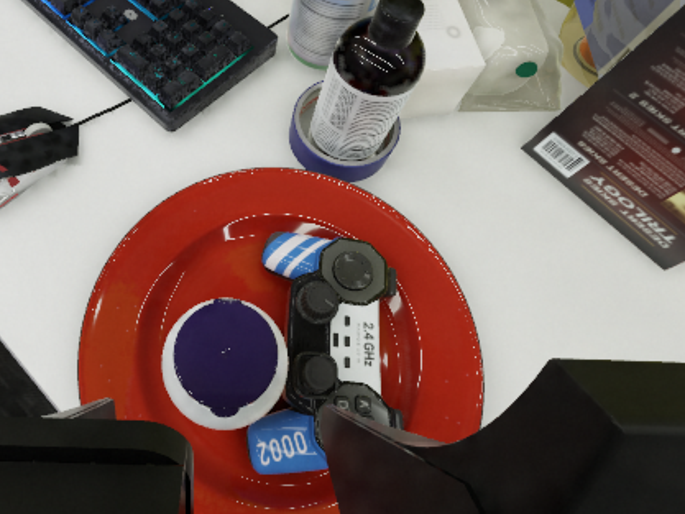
(1) For my depth test, please say which of the point at 508,165 and the dark bottle at 373,94 is the farther object.
Solution: The point at 508,165.
(2) Determine whether the point at 480,66 is positioned at a distance of less than 20 centimetres from the camera. (yes/no)
Solution: No.
(3) How far do you reckon the dark bottle at 373,94 is from the point at 66,229?
Solution: 24.0 centimetres.
(4) What is the depth value of the point at 337,64?
Solution: 27.7 centimetres.
(5) Depth of the point at 426,493 from the viewer?
Solution: 9.1 centimetres.
